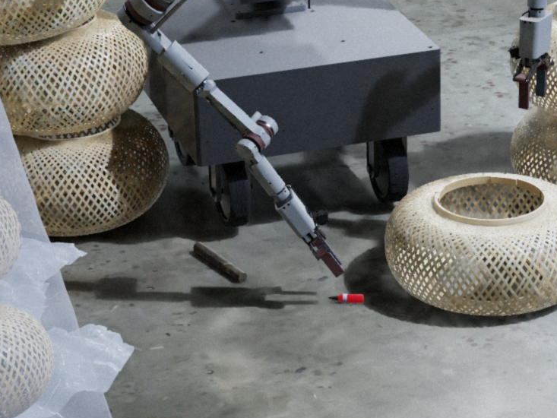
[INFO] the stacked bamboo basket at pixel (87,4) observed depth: 15 feet
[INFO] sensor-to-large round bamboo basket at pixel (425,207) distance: 14 feet
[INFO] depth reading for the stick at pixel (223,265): 15 feet
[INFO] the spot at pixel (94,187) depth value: 15 feet
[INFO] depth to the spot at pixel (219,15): 16 feet
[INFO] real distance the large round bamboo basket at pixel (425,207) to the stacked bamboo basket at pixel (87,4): 3 feet
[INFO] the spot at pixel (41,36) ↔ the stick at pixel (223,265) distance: 2 feet
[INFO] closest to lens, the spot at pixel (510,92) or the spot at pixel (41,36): the spot at pixel (41,36)
